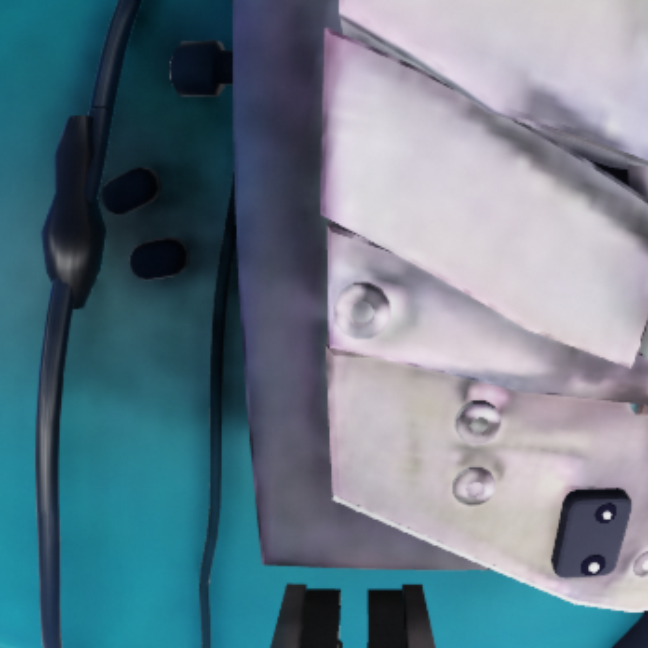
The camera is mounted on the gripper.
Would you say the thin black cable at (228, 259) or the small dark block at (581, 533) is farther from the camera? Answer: the thin black cable
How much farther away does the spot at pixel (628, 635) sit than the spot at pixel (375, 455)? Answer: 10.9 centimetres
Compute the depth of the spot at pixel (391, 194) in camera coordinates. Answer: 6.9 centimetres
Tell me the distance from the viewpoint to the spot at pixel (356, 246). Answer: 7.8 centimetres
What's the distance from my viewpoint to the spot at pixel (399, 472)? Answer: 9.8 centimetres
